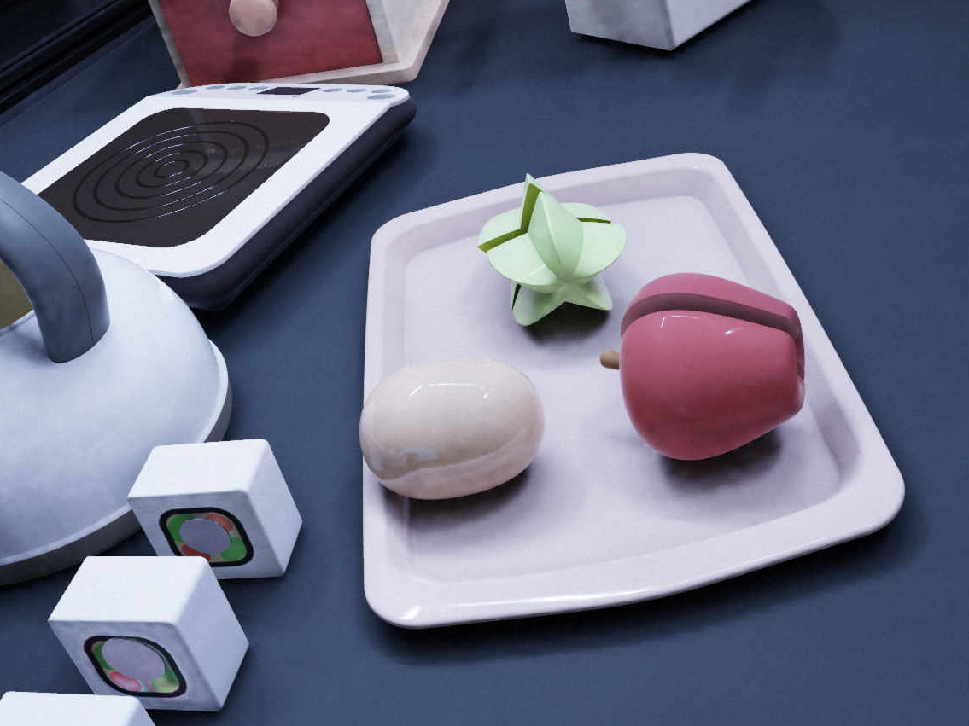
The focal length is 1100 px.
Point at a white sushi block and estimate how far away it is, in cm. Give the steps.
Pixel: (257, 534)
Endpoints: (136, 517), (295, 505)
Size in the image = √((295 - 136)² + (517 - 505)²) = 159 px
Real size ≈ 4.5 cm
Distance = focal length × real size / size in the image = 1100 × 4.5 / 159 = 31.1 cm
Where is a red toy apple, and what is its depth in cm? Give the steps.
Pixel: (739, 366)
Endpoints: (623, 401), (796, 312)
Size in the image = √((796 - 623)² + (401 - 312)²) = 195 px
Real size ≈ 5.4 cm
Distance = focal length × real size / size in the image = 1100 × 5.4 / 195 = 30.5 cm
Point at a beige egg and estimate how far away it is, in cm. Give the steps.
Pixel: (501, 428)
Endpoints: (360, 442), (544, 412)
Size in the image = √((544 - 360)² + (442 - 412)²) = 186 px
Real size ≈ 5.4 cm
Distance = focal length × real size / size in the image = 1100 × 5.4 / 186 = 31.9 cm
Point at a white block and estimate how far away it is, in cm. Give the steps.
Pixel: (167, 640)
Endpoints: (55, 633), (244, 633)
Size in the image = 244 - 55 = 189 px
Real size ≈ 4.8 cm
Distance = focal length × real size / size in the image = 1100 × 4.8 / 189 = 27.9 cm
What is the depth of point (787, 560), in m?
0.292
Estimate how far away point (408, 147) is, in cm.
54.3
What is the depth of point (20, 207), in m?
0.316
